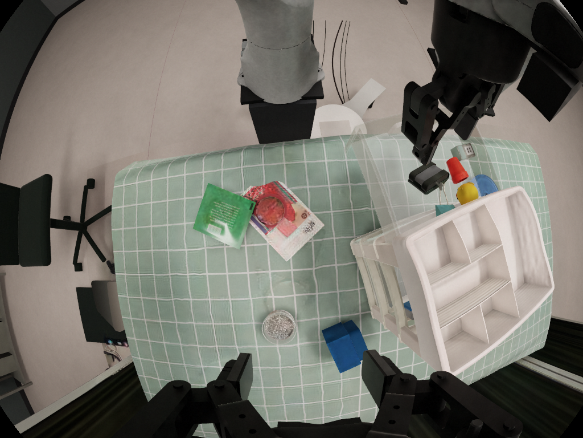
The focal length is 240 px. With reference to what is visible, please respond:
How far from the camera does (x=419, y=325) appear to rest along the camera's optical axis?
0.667 ft

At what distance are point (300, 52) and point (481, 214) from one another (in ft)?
1.169

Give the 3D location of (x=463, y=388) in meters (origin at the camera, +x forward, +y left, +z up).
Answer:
(0.065, -0.074, -0.073)

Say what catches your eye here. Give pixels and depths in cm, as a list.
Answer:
- green packet [231, 217]: 41.2 cm
- office chair [27, 204]: 66.4 cm
- blue block [348, 353]: 33.4 cm

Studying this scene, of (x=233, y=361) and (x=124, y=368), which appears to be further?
(x=124, y=368)

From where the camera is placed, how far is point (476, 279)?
22.2cm

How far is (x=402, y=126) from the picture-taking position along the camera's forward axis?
17.7 cm

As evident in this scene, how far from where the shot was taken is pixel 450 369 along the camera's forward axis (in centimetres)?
16.6

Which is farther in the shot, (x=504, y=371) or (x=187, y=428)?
(x=504, y=371)

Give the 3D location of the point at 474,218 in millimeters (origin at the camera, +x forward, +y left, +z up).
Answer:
(230, -222, 0)

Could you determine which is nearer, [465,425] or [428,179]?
[465,425]

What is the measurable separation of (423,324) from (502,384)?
721 mm

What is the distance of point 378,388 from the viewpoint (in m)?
0.097

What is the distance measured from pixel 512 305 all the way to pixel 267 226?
39.3 cm

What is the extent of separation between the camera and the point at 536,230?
0.192 m

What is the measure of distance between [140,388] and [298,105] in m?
1.141

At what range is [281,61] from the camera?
0.332 metres

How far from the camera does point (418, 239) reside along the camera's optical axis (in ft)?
0.745
